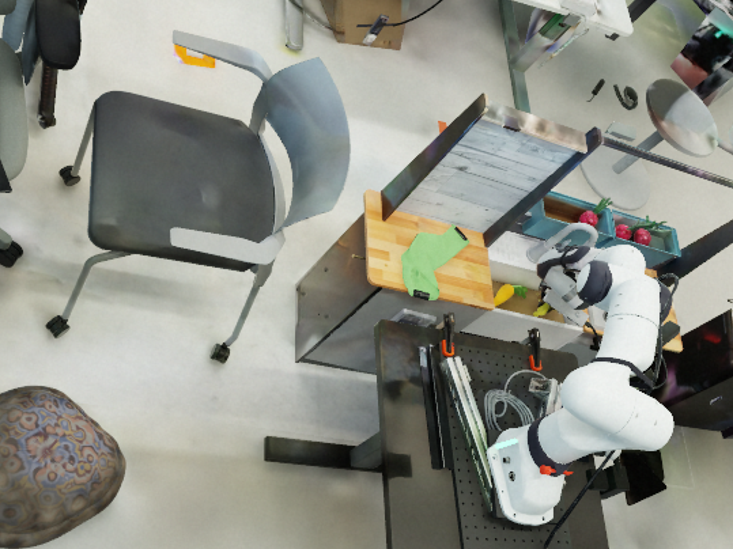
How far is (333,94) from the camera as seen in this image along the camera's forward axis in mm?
2399

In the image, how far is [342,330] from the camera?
8.952 feet

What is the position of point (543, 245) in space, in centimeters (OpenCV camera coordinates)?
(51.2, -8.5, 273.4)

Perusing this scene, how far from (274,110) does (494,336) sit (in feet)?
2.990

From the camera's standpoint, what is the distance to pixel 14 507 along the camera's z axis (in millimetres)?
2247

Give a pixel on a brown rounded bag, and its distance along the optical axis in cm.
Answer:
(34, 449), 231.3 cm

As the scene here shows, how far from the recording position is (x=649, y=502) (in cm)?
335.7

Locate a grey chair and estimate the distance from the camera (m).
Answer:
[150,189], 2.376 m

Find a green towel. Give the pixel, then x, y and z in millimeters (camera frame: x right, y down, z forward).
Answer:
(424, 256), at (159, -50, 2578)

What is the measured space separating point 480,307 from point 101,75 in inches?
56.93

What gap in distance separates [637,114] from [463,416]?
272.2 centimetres

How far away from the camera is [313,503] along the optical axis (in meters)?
2.732

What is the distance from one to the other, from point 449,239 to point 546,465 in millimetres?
814

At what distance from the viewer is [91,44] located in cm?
310.1

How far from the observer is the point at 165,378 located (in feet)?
8.827

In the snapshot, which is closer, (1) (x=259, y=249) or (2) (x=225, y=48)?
(1) (x=259, y=249)

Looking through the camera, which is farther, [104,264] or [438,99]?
[438,99]

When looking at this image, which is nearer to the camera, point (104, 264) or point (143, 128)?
point (143, 128)

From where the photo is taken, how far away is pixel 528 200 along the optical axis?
2.567 meters

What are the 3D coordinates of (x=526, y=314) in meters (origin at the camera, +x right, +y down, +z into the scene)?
(0.475, 0.119, 2.795)
